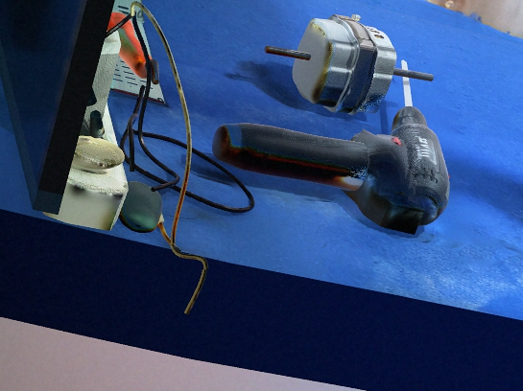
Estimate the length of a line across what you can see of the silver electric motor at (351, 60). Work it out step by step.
Physical size ≈ 9.0 cm
Edge pixels: (313, 103), (378, 30)
Size in the image = √((378 - 313)² + (103 - 30)²) = 98 px
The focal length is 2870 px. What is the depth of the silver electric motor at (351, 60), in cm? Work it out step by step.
Depth = focal length × physical size / size in the image = 2870 × 9.0 / 98 = 263.6 cm
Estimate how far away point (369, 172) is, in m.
2.373
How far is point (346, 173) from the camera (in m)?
2.368
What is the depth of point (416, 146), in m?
2.412
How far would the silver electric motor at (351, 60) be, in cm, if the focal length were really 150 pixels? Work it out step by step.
Depth = focal length × physical size / size in the image = 150 × 9.0 / 98 = 13.8 cm
